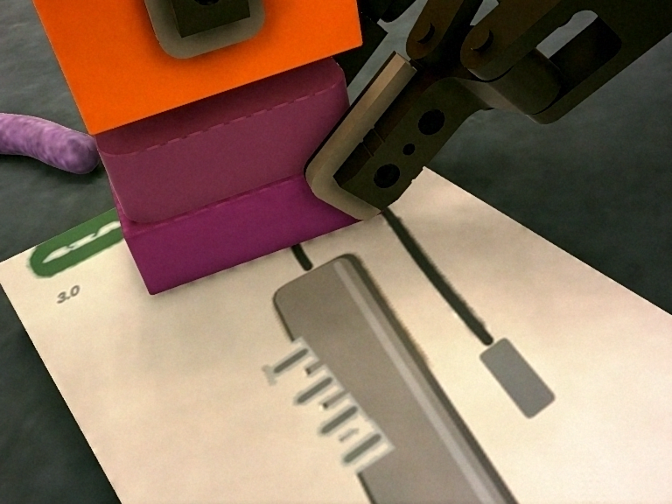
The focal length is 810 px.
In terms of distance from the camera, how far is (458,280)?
7.36 inches

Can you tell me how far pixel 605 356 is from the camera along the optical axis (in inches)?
6.40

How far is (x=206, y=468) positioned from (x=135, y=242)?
2.34 inches

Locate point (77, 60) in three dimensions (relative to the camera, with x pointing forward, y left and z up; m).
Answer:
(0.162, 0.052, 0.038)

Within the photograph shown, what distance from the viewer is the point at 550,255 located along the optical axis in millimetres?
188

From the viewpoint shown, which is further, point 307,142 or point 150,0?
point 307,142

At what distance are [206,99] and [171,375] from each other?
0.215 feet

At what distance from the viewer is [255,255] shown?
8.06 inches

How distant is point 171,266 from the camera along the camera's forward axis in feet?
0.650

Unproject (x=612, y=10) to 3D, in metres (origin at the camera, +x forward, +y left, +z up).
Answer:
(0.151, -0.052, 0.045)

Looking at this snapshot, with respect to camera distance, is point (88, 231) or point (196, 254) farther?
point (88, 231)

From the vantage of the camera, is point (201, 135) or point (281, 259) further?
point (281, 259)

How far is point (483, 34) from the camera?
15.9 cm

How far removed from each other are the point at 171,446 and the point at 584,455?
0.080 metres

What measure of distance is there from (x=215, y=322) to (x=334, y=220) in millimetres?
41

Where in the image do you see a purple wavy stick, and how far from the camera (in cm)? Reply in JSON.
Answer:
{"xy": [17, 139], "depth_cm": 30.2}

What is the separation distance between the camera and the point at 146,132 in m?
0.186

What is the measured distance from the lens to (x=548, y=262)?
0.186m
